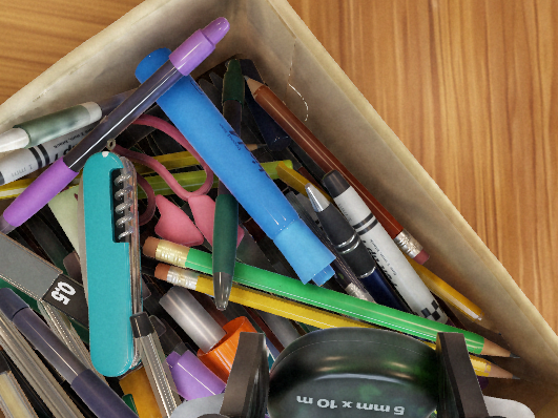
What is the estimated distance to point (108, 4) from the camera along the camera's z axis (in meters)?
0.352

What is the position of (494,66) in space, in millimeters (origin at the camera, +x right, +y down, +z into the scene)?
(123, -81, 359)

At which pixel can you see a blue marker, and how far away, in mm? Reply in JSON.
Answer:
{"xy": [235, 163], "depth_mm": 269}

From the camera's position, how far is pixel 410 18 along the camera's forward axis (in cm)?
35.9

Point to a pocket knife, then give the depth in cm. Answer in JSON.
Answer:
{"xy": [119, 234], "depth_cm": 26.5}

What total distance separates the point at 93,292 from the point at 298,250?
0.278 feet

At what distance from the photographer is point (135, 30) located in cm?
24.9

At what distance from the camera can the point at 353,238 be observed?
0.275 meters

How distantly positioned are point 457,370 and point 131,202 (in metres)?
0.157

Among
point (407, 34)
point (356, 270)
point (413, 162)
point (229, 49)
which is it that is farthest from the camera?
point (407, 34)

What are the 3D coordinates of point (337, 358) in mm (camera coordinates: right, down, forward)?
(16, 41, 169)

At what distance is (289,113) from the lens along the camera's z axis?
29.0 centimetres

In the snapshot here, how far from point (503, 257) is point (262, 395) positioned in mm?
228

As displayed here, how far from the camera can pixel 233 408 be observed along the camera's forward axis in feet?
0.480

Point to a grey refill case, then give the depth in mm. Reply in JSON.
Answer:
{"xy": [70, 293], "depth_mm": 279}

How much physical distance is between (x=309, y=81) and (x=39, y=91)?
0.351ft

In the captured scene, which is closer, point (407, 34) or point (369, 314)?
point (369, 314)

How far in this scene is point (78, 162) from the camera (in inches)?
10.89

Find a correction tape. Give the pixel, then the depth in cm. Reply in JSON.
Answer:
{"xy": [354, 412], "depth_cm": 17.5}

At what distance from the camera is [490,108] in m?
0.356
